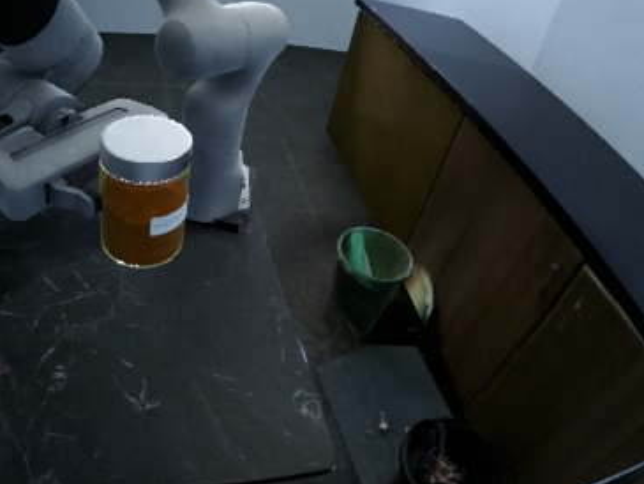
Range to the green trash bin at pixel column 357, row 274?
I'd estimate 5.2 ft.

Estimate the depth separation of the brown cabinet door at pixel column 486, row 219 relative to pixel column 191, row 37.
It's 3.0 ft farther away.

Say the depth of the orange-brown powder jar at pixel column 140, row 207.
Looks like 1.3 ft.

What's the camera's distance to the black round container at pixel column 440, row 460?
Around 4.4 ft.

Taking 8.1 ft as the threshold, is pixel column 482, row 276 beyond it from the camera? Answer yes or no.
No.

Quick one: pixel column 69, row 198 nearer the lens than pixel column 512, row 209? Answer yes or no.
Yes.

